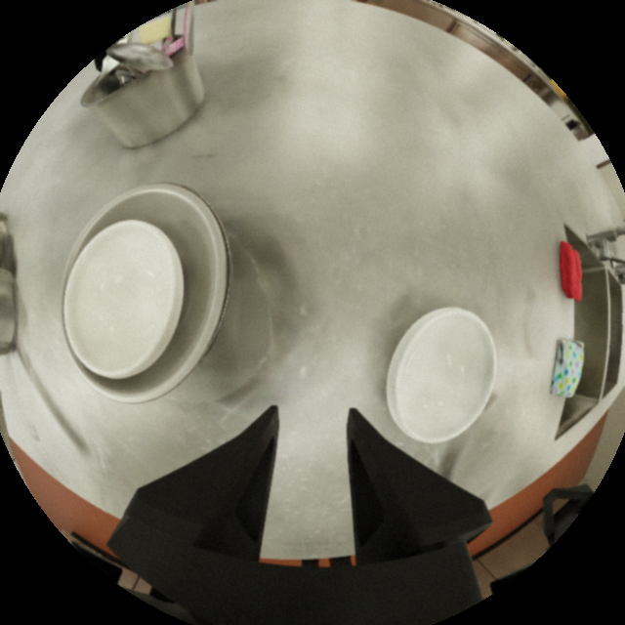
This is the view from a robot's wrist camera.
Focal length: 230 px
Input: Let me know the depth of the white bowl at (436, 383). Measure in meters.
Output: 0.209
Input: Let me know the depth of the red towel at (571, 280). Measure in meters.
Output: 0.225
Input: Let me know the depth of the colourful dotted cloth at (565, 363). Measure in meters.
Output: 0.227
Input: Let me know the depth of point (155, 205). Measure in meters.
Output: 0.154
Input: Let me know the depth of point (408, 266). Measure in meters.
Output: 0.217
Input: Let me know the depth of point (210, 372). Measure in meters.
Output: 0.195
